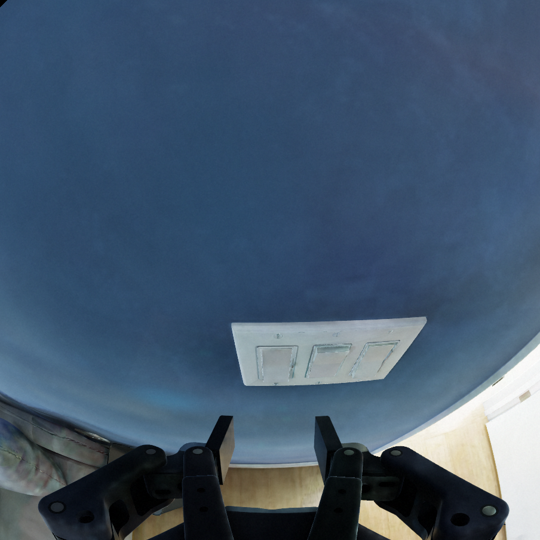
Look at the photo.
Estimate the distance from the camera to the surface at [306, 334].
19.8 cm
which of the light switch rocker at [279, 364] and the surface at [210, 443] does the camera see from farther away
the light switch rocker at [279, 364]
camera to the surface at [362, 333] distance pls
19.9 cm
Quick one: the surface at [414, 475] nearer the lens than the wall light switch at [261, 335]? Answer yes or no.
yes
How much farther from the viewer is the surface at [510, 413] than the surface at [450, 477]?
78.8 cm
